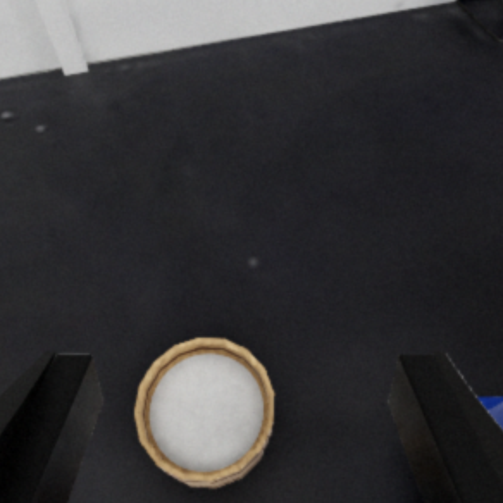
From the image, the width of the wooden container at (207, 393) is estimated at 7.2 cm.
